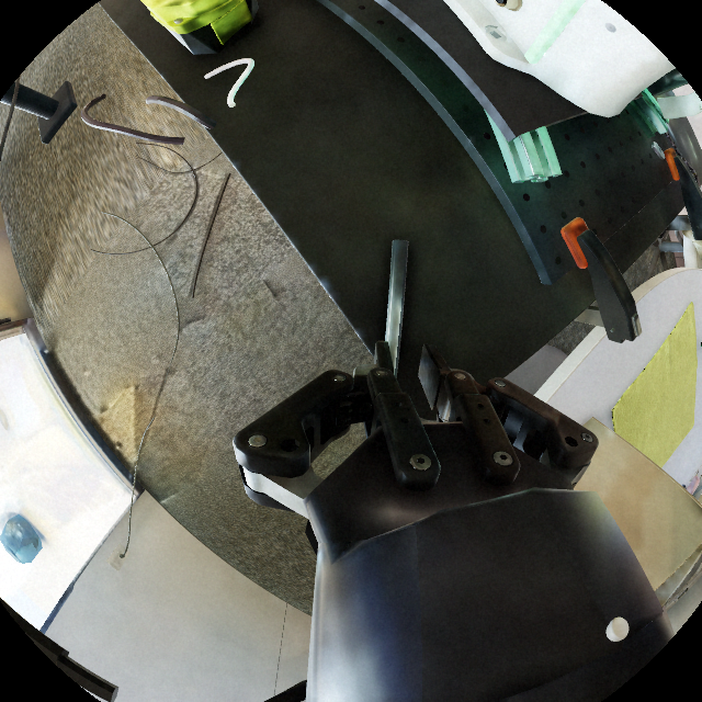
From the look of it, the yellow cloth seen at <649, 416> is 34.3 cm from the camera.
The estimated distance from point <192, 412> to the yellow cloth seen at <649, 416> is 145.1 cm.
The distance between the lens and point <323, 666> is 2.9 cm.
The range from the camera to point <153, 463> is 118.3 cm.
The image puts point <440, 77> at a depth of 13.8 cm.
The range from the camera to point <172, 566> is 104.2 cm.
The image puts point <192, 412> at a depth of 111.0 cm.
